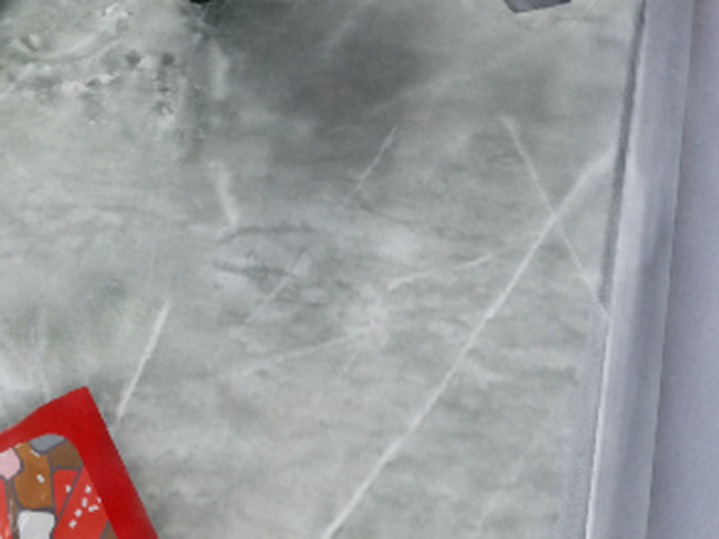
Please compute the straight-line distance between the surface at column 33, row 338 and the surface at column 257, row 311. Report lengths in metres. Use a full sentence.
Answer: The surface at column 257, row 311 lies at a distance from the surface at column 33, row 338 of about 0.090 metres.
Estimate how far from the lens the surface at column 478, row 395 is. Report lengths in metres. Use a full sentence.
Answer: From the lens, the surface at column 478, row 395 is about 0.456 metres away.
Depth reading at the surface at column 663, row 503 (metres)? Use a full sentence.
Answer: The camera is separated from the surface at column 663, row 503 by 0.450 metres.
Tell me if the surface at column 40, row 72 is beyond 0.3 metres from the camera.
Answer: yes
Depth of the surface at column 33, row 338 from the viewer (metres)? Use a full sentence.
Answer: The estimated depth of the surface at column 33, row 338 from the camera is 0.453 metres.
